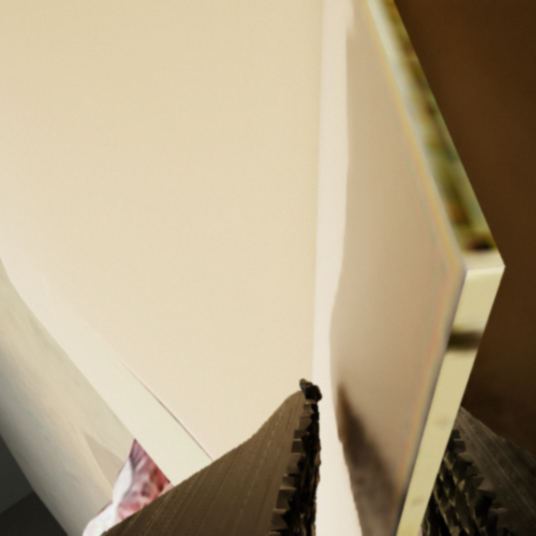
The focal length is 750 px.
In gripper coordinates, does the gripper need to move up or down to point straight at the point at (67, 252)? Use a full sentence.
For pointing at the point at (67, 252), the required vertical shift in the gripper frame is down.
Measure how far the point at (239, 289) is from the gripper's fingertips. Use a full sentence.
Right now, the point at (239, 289) is 6.3 cm from the gripper tips.
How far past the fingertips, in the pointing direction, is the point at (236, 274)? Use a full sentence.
Counting only the direction the gripper points, the point at (236, 274) is ahead of the jaw tips by 5.3 cm.
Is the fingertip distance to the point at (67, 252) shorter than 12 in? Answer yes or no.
Yes.
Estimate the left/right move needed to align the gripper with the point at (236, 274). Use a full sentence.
The sideways correction needed to align the end effector with the point at (236, 274) is 3.1 cm to the left.
